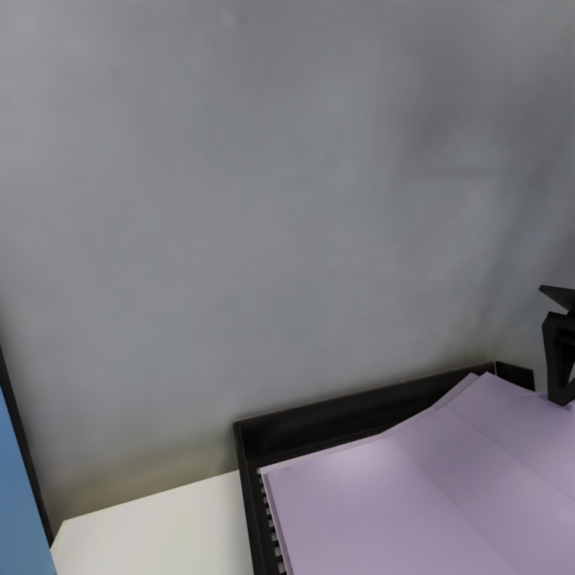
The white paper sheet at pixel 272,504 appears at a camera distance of 12.2 inches.
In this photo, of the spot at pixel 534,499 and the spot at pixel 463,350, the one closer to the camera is the spot at pixel 534,499.
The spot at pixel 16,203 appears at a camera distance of 11.8 inches.
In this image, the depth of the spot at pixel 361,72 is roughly 14.6 inches.
